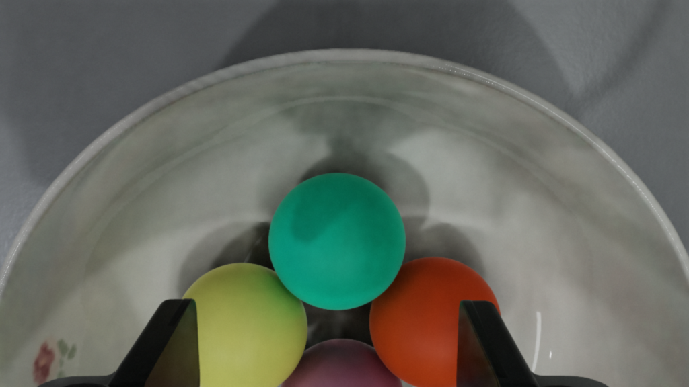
In this picture, how far from the camera is the green ball located at (331, 222)? Reply in plain English.
The distance between the camera and the green ball located at (331, 222) comes out to 18.1 cm.
What is the depth value of the surface at (288, 374)? Reply in plain English.
The distance from the camera to the surface at (288, 374) is 20.0 cm.
what is distance between the surface at (546, 291) and the surface at (282, 340)
Reply in plain English.
The direct distance between the surface at (546, 291) and the surface at (282, 340) works out to 8.4 cm.
